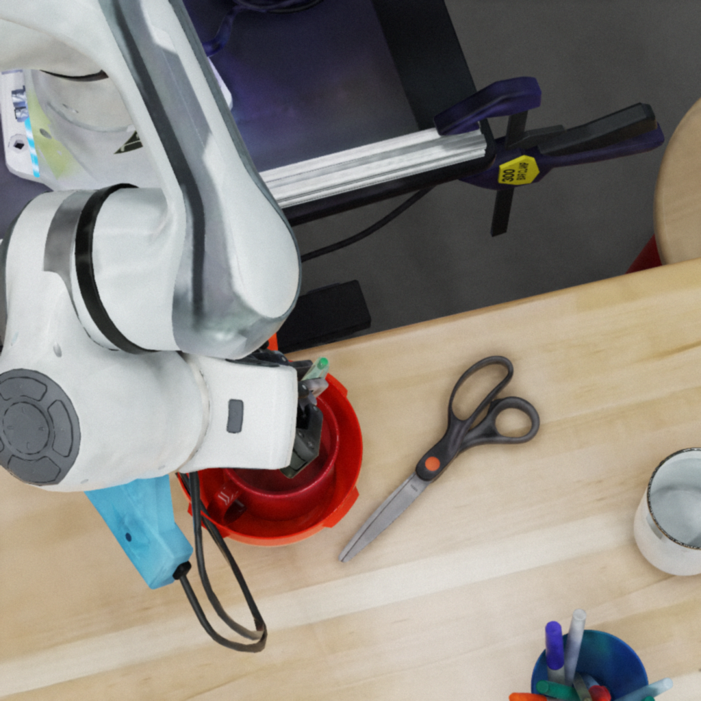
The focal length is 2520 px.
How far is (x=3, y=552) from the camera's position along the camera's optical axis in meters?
1.86

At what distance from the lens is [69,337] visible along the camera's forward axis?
1.45 m

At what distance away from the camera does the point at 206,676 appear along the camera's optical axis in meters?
1.83

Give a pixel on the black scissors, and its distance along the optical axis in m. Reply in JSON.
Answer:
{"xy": [461, 442], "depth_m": 1.877}

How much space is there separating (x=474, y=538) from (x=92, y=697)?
0.994 feet

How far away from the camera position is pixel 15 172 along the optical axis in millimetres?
1992

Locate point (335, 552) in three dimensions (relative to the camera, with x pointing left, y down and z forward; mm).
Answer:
(11, 149, 1861)

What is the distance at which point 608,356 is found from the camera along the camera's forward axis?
6.280 ft

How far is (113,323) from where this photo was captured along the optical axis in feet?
4.78

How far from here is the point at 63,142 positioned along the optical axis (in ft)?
6.27

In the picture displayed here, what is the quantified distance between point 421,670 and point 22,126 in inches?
21.33

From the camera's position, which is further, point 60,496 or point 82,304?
point 60,496

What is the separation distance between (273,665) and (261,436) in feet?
1.11

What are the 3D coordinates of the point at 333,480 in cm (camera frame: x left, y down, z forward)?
(1.2, 9.6, 187.4)

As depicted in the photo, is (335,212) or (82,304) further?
(335,212)

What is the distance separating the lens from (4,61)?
166.4 centimetres

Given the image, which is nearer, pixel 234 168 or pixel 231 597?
pixel 234 168

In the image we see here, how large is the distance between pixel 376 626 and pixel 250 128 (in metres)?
0.43
